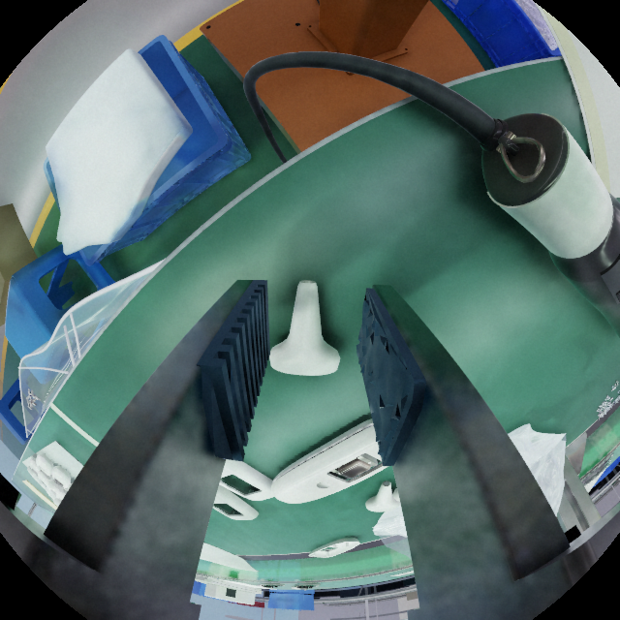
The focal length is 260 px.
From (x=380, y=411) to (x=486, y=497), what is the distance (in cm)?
3.3

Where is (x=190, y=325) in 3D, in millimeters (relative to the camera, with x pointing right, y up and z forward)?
(-50, -6, 103)

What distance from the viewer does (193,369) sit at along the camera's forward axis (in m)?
0.034

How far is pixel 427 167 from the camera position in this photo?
0.076m

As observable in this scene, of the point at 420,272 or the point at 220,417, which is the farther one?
the point at 420,272

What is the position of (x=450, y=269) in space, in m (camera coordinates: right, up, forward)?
(0.055, 0.016, 0.091)

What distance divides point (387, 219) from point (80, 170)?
69.8cm

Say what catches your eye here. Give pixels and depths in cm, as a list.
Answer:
- black electric screwdriver (582, 230): 4.4 cm
- small white tip cap (307, 360): 9.3 cm

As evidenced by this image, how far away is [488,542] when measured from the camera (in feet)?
0.043

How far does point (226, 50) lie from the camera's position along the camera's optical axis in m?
0.375

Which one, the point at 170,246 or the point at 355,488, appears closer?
the point at 355,488

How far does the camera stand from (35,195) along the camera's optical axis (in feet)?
2.277

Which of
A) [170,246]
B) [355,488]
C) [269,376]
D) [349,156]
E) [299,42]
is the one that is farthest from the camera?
[170,246]

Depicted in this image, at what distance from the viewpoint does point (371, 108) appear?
1.459 ft

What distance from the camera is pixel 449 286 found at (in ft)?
0.308

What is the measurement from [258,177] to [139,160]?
415mm

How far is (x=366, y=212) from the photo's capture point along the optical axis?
0.274ft

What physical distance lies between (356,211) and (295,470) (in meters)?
0.132
